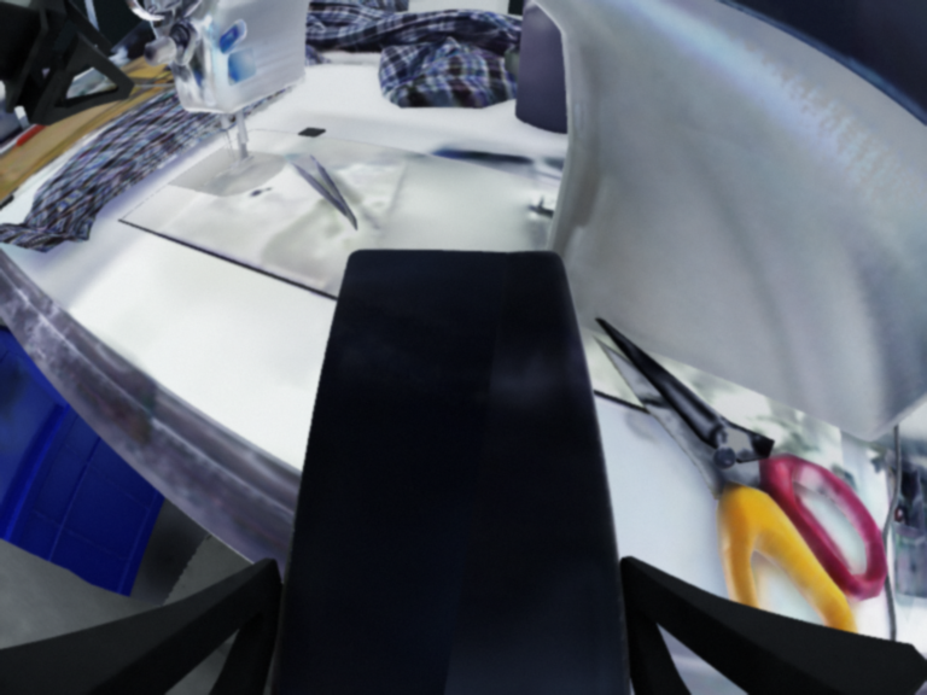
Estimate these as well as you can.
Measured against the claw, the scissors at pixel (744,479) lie right.
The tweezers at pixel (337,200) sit 25.3 cm from the gripper's fingertips.
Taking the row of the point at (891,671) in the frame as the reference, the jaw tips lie above it.
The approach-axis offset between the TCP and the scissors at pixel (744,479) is 5.8 cm.
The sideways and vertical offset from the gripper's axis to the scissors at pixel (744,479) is 13.3 cm right and 1.4 cm down.
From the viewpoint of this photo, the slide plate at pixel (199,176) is 31.9 cm away.
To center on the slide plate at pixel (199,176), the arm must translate left.
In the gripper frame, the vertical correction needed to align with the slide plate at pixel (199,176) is 15.9 cm up.
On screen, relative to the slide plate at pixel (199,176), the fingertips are lower.
